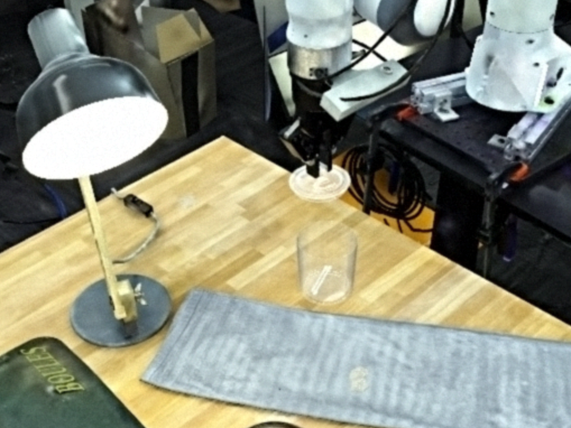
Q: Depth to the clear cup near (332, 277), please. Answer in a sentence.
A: I'd say 121 centimetres.
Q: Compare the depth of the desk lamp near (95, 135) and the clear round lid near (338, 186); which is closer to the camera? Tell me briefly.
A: The desk lamp.
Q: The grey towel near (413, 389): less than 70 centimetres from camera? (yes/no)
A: No
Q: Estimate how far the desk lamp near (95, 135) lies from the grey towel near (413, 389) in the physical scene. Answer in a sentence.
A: My estimate is 52 centimetres.
